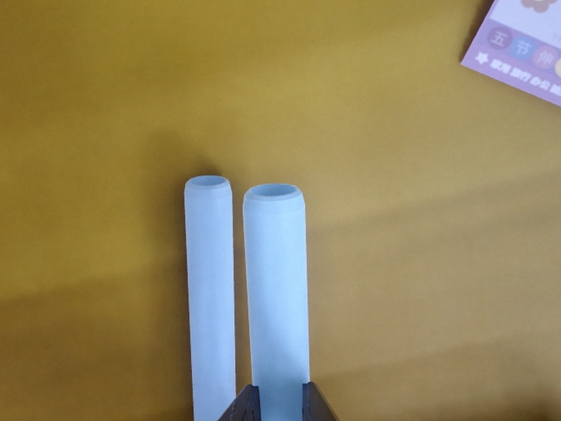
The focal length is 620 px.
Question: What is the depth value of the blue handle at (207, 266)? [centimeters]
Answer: 17.5cm

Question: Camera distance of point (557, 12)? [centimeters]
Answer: 15.7cm

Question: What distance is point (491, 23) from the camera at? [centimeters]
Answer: 16.0cm

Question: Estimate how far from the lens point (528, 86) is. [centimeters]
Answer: 16.7cm

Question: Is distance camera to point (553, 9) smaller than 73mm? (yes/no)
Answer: no

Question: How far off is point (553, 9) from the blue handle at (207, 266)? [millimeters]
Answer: 114mm

